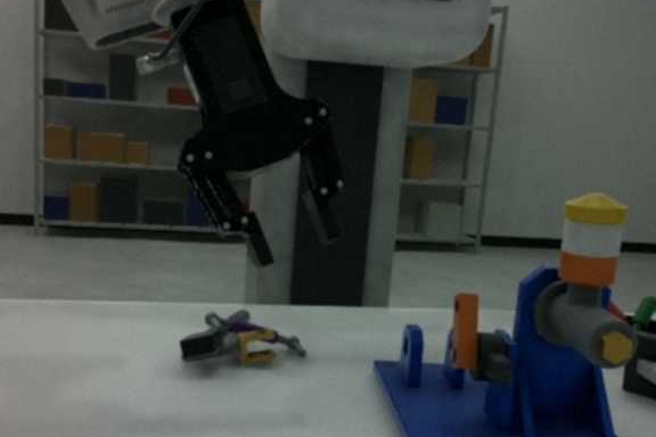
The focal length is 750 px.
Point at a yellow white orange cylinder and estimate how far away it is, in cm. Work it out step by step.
Pixel: (589, 254)
Endpoints: (588, 286), (597, 193)
Apparent span = sqrt((597 - 588)^2 + (286 - 193)^2) = 93 px
Physical span ≈ 4.6 cm
Depth = focal length * physical span / apparent span = 750 * 4.6 / 93 = 37.1 cm
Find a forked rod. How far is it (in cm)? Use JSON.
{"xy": [248, 357], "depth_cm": 50.2}
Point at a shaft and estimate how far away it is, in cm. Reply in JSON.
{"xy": [215, 340], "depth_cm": 47.6}
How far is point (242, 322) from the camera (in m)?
0.520
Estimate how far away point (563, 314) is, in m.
0.380
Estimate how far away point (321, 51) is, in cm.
72.4
